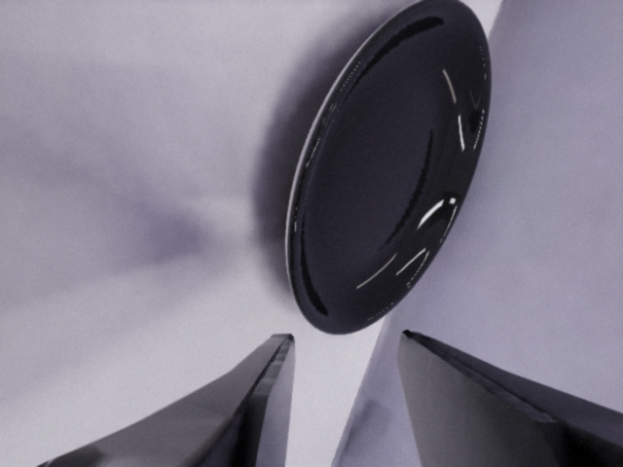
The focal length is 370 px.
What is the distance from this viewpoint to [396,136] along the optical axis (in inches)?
6.90

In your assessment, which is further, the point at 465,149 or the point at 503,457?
the point at 465,149

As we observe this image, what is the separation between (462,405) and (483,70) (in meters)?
0.170

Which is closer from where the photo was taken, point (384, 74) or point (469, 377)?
point (469, 377)

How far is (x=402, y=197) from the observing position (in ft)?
0.670

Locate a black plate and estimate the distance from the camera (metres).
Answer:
[406,163], 0.193 metres

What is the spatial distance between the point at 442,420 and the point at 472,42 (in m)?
0.158

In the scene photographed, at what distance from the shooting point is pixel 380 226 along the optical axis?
19.8 centimetres

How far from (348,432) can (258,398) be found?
340 mm

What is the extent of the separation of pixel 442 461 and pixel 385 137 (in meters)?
0.131

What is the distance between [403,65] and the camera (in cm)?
15.6

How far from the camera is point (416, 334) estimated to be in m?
0.097

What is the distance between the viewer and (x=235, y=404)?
0.048 m

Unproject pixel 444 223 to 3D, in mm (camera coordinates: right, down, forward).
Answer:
(82, -6, 230)

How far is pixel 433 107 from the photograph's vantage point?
0.623ft

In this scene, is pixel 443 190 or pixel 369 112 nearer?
pixel 369 112

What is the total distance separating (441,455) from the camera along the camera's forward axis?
7.3 centimetres

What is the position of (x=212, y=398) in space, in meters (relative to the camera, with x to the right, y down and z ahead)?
(-0.013, 0.022, 0.051)
